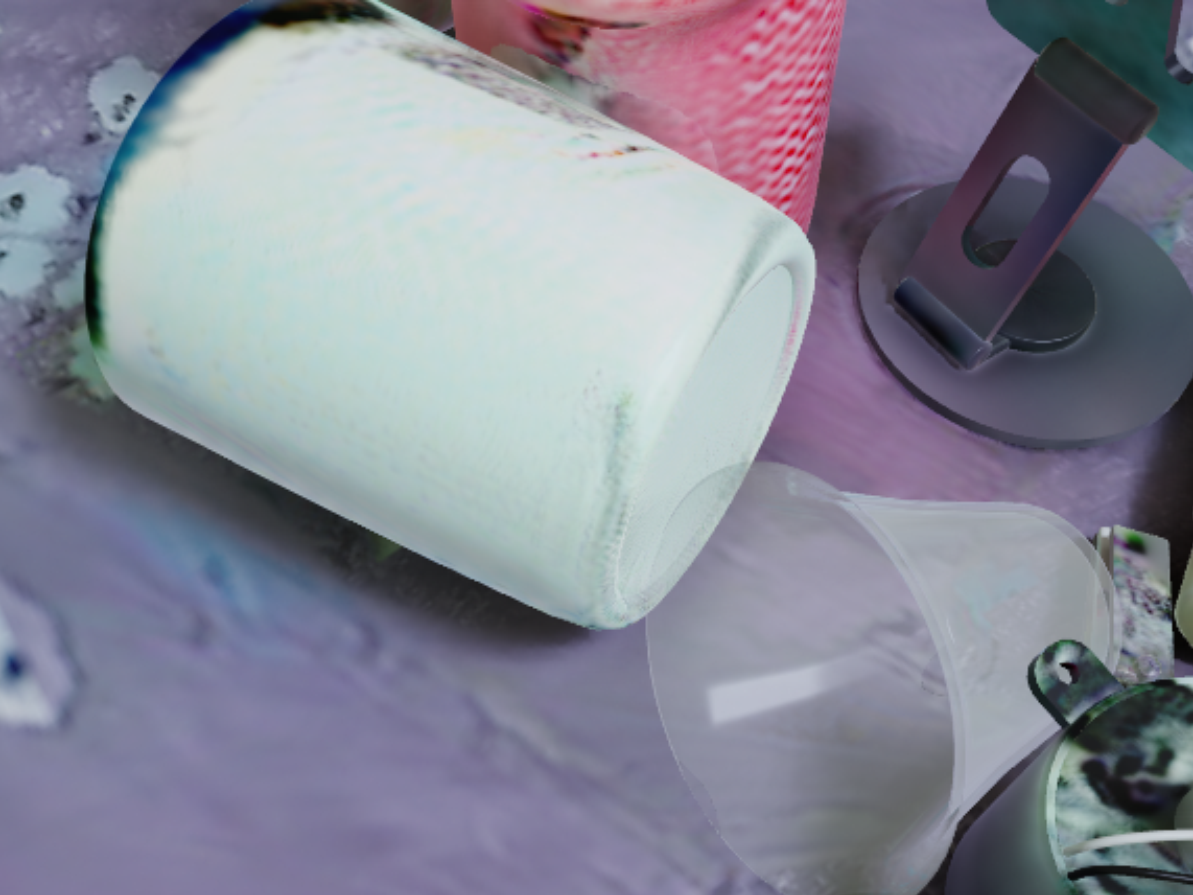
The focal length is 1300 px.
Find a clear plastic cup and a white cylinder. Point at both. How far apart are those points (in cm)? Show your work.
Clear plastic cup: pixel (840, 747), depth ≈ 25.0 cm
White cylinder: pixel (556, 300), depth ≈ 20.1 cm
Gap in the image plane ≈ 9.2 cm
Depth gap = 25.0 − 20.1 = 4.9 cm
Straight-line distance = √(gap in the image plane² + depth gap²) = √(9.2² + 4.9²) = 10.4 cm
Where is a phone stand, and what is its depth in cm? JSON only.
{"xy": [1070, 325], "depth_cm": 30.2}
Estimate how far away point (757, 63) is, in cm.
24.4
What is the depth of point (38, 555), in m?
0.262
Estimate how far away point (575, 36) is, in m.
0.231
